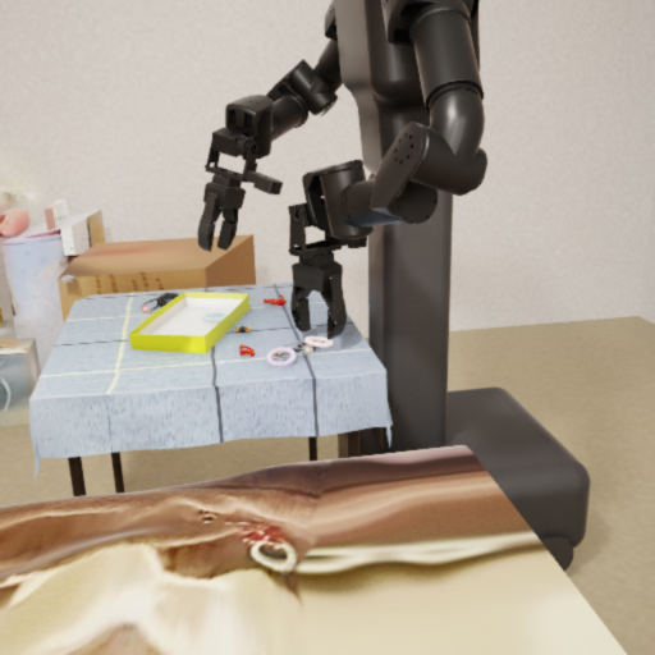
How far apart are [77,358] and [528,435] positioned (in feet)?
3.163

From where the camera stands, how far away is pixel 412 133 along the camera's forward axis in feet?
3.416

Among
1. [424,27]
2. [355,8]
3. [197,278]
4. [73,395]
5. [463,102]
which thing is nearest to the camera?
[463,102]

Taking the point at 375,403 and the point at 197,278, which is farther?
the point at 197,278

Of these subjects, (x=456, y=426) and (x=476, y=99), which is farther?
(x=456, y=426)

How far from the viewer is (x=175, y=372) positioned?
134.6 cm

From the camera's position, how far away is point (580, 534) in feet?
5.172

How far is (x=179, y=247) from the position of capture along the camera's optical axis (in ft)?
8.099

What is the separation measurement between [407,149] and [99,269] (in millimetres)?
1412

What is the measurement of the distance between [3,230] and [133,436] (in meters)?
1.323

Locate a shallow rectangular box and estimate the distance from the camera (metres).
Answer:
(187, 330), 1.564 metres

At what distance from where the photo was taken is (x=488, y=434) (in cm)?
168.5

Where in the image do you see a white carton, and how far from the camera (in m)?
(58, 211), 2.422 m

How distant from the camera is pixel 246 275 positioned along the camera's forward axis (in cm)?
258.3

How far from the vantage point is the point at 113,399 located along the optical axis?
4.147 ft

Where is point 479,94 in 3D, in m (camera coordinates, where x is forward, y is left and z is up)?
(1.079, -0.215, 0.332)

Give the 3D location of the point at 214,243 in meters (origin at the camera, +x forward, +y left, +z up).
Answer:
(2.512, 0.375, 0.277)

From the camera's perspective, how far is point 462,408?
1813 mm

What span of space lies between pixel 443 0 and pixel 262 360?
67.4cm
